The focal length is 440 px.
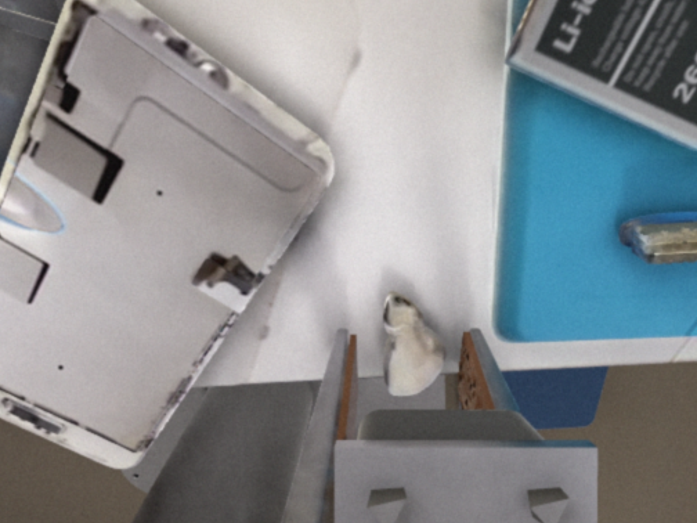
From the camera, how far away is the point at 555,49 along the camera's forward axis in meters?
0.108

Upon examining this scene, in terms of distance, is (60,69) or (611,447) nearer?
(60,69)

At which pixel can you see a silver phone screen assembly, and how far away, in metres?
(96, 176), 0.134 metres

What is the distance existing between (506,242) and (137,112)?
113 mm

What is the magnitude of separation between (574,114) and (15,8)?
0.152 meters

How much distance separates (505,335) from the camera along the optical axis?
5.81 inches

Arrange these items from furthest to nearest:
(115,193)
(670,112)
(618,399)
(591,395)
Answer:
(618,399) > (591,395) > (115,193) > (670,112)

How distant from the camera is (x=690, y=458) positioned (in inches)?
45.09

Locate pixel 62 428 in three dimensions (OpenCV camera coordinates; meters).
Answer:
(-0.107, 0.063, 0.173)

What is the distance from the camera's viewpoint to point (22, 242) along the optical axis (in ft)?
0.472

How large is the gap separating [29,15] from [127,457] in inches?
5.96

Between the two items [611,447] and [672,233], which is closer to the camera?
[672,233]

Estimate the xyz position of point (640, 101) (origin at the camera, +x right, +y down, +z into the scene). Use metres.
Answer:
(0.077, -0.042, 0.111)

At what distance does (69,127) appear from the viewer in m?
0.129

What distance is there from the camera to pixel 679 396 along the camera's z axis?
1071mm

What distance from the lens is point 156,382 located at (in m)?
0.161

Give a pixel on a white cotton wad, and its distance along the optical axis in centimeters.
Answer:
(405,342), 14.7 centimeters

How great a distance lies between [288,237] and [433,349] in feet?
0.202

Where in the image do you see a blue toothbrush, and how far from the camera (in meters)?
(653, 244), 0.116 meters

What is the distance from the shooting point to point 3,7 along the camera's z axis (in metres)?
0.126
